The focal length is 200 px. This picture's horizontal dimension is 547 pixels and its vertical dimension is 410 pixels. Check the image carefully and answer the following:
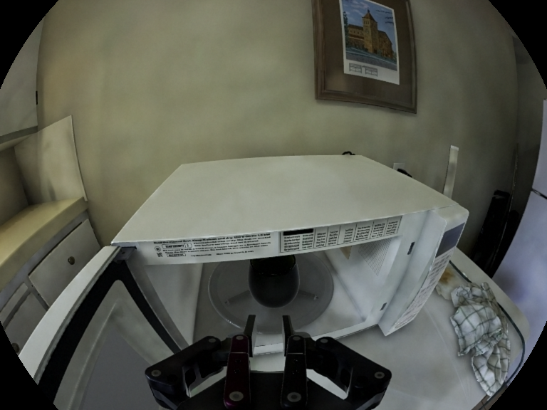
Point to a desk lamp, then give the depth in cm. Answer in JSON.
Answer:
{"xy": [449, 184], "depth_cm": 49.9}

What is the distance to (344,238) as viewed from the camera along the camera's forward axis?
0.753ft

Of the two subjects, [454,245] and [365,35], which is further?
[365,35]

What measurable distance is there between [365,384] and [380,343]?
1.284ft

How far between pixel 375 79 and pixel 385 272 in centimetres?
66.7

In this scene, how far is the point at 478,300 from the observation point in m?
0.316

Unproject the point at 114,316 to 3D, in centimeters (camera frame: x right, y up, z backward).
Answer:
(-17.4, -12.2, -15.2)

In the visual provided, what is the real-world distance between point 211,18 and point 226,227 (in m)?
0.691

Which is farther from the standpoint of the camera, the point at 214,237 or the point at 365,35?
the point at 365,35

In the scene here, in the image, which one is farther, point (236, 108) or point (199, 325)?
point (236, 108)

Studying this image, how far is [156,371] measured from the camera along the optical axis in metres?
0.071

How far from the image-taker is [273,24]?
486 mm

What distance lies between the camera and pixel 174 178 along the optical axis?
1.256ft

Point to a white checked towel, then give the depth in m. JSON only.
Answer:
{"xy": [470, 320], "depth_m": 0.271}

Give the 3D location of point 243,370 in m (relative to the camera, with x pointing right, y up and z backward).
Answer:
(-0.015, -0.086, -0.081)

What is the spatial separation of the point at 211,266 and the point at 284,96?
0.563 m

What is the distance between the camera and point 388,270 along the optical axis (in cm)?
28.4

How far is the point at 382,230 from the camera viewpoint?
0.236 meters

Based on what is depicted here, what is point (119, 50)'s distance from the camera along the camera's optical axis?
0.424 m
